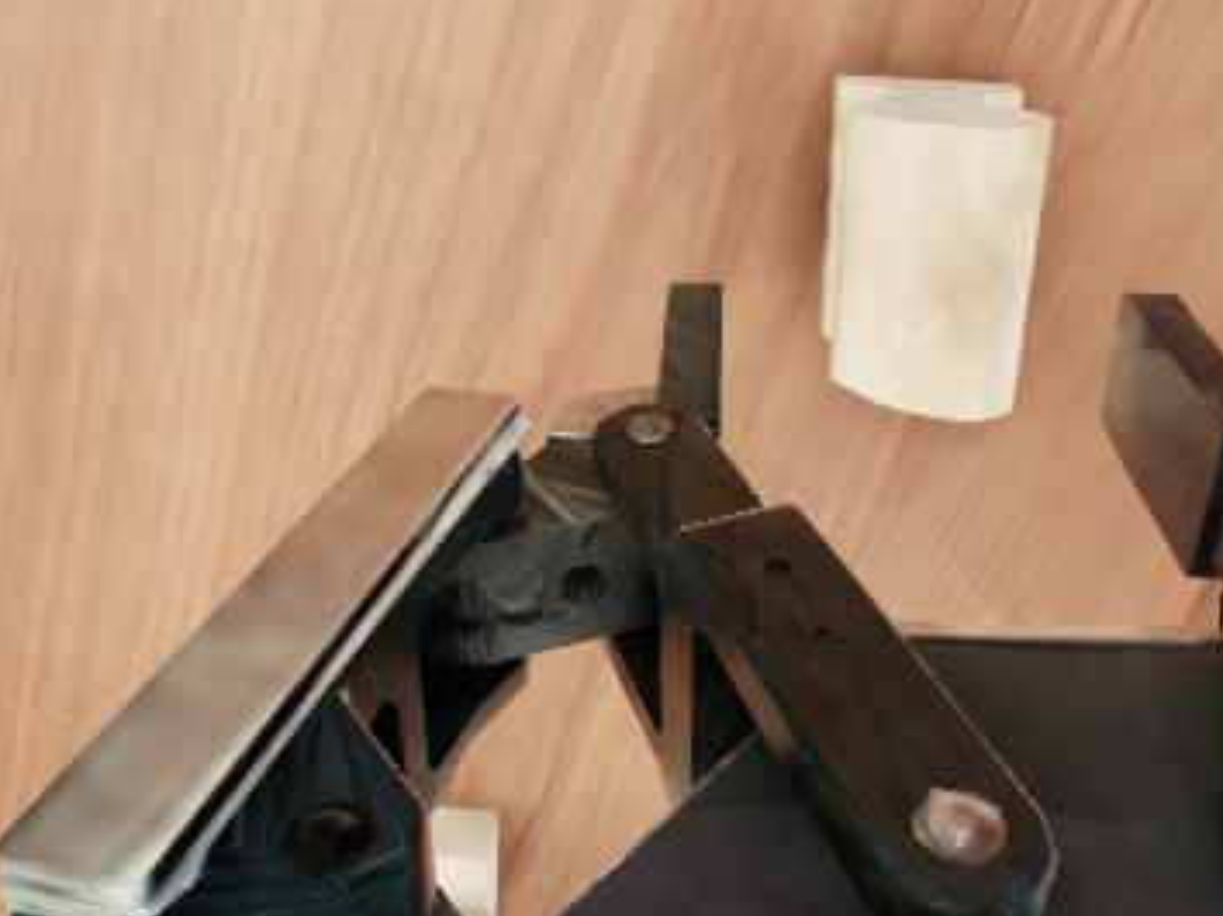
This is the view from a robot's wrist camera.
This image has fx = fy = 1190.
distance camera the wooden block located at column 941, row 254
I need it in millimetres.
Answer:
~182 mm
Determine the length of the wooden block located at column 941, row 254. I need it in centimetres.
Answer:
~5.5 cm
